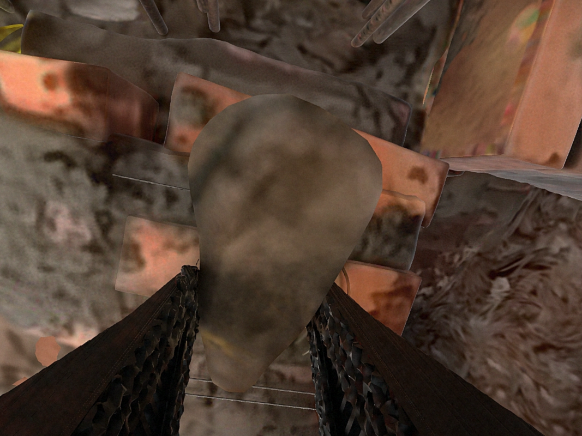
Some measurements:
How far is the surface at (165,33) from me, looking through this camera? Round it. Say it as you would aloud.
Twenty-three centimetres.

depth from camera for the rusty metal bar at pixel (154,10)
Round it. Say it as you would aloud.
Twenty centimetres.

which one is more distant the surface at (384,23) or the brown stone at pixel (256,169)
The surface at (384,23).

